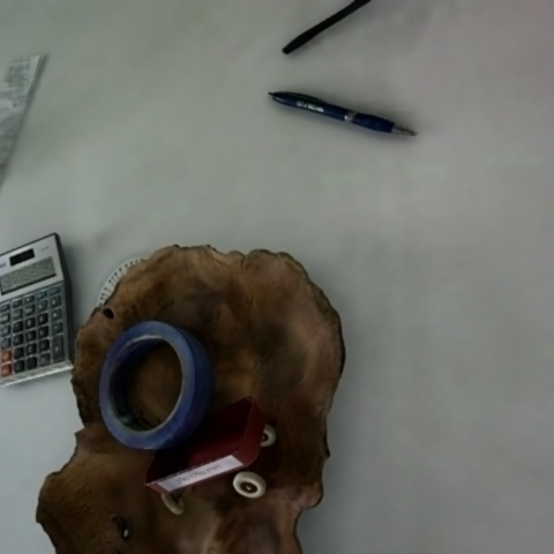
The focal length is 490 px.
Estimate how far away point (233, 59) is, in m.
0.492
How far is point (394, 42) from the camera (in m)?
0.413
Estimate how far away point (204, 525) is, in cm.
36.9
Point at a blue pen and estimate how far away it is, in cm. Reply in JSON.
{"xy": [306, 102], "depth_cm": 42.6}
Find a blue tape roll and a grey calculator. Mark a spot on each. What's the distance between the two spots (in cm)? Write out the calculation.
Blue tape roll: pixel (120, 366), depth ≈ 40.3 cm
Grey calculator: pixel (25, 298), depth ≈ 52.5 cm
Gap across the image ≈ 13.4 cm
Depth gap = 52.5 − 40.3 = 12.2 cm
Straight-line distance = √(gap across the image² + depth gap²) = √(13.4² + 12.2²) = 18.1 cm
